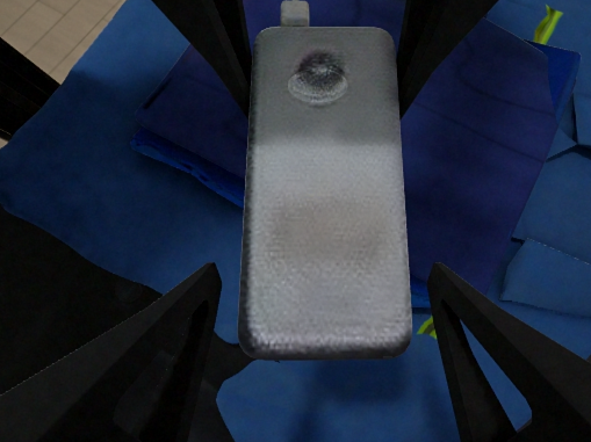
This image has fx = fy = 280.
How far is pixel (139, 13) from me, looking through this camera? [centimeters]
37.2
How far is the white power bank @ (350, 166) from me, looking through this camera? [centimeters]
12.3
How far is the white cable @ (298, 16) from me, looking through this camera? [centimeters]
15.2
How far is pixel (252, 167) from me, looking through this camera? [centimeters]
12.8
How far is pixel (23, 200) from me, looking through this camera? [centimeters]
29.1
